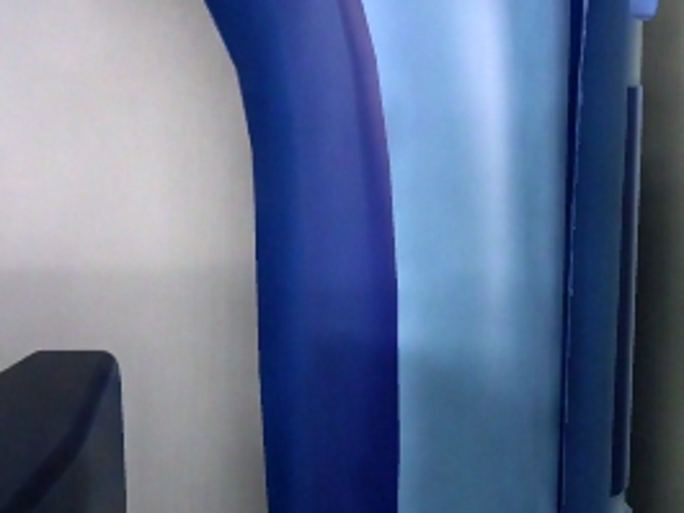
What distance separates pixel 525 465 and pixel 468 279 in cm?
1.2

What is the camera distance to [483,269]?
4.13 inches

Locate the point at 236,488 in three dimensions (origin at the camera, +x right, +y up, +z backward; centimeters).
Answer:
(-0.8, -1.7, -13.4)

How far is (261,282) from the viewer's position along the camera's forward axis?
10.8 cm

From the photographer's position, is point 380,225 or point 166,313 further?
point 166,313

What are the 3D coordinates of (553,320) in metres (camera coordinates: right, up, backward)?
(0.013, -0.004, -0.108)

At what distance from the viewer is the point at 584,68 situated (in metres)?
0.11

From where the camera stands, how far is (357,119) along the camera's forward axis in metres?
0.10

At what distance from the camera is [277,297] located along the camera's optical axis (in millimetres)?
107

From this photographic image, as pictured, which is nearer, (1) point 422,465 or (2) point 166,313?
(1) point 422,465

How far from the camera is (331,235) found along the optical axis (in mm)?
106

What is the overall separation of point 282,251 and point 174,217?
0.089ft

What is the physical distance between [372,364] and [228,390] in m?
0.03

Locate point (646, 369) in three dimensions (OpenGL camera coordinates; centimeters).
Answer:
(2.2, -0.8, -12.8)

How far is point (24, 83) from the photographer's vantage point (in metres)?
0.13

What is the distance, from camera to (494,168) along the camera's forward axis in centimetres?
10.4

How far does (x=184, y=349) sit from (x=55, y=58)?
2.4cm

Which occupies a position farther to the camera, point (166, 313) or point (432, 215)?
point (166, 313)

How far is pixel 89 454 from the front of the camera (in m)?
0.07
